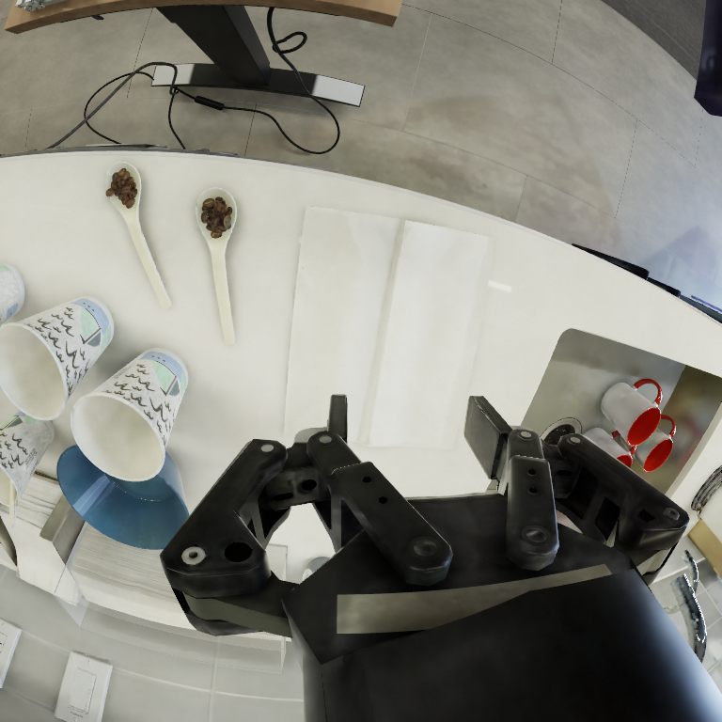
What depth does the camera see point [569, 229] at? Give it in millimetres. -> Measured from the camera, point [569, 229] is 1175 millimetres away.
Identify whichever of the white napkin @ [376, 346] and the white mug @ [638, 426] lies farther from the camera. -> Between the white napkin @ [376, 346] and the white mug @ [638, 426], the greater distance from the camera belongs to the white mug.
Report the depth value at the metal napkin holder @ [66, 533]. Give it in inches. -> From the lens, the metal napkin holder @ [66, 533] is about 13.5 inches away.
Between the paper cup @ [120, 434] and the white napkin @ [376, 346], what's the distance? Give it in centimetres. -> The paper cup @ [120, 434] and the white napkin @ [376, 346] sit about 26.2 centimetres from each other.
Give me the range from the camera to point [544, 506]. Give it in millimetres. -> The range from the camera to point [544, 506] is 79 millimetres.
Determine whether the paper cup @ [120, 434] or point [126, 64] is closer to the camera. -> Between the paper cup @ [120, 434] and point [126, 64], the one that comes first in depth is the paper cup @ [120, 434].
